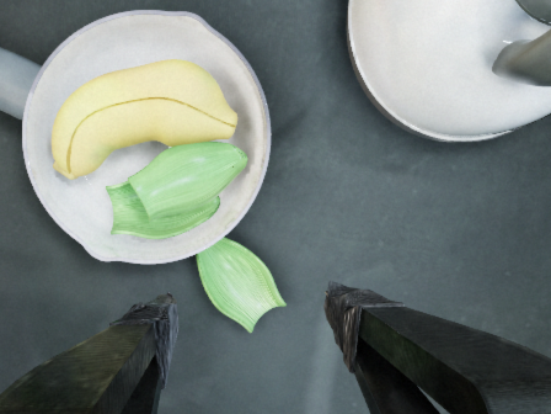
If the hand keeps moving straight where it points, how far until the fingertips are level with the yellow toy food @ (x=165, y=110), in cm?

6.9 cm

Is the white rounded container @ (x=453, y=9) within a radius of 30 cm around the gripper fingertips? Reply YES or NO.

YES

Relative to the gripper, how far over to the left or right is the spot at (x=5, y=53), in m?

left: 0.105 m

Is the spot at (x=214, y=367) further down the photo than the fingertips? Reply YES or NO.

YES

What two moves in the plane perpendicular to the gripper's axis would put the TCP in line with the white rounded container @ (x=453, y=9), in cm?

right: 8.1 cm; up: 8.8 cm

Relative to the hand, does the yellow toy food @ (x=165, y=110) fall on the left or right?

left

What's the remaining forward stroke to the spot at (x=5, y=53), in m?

0.092 m

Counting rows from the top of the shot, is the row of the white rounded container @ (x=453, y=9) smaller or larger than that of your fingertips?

smaller

